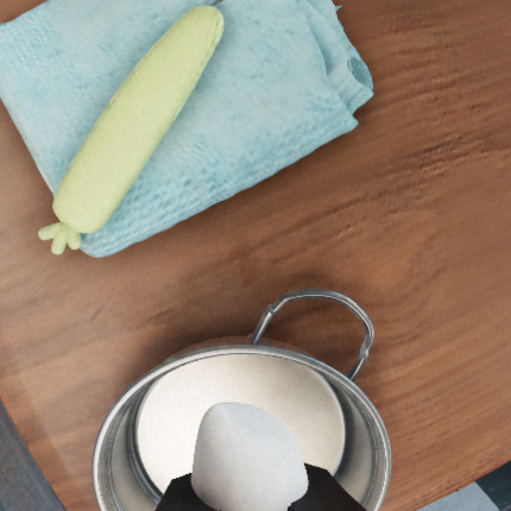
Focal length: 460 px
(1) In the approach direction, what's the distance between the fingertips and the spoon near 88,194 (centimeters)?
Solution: 4.4 cm
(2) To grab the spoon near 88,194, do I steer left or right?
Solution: left
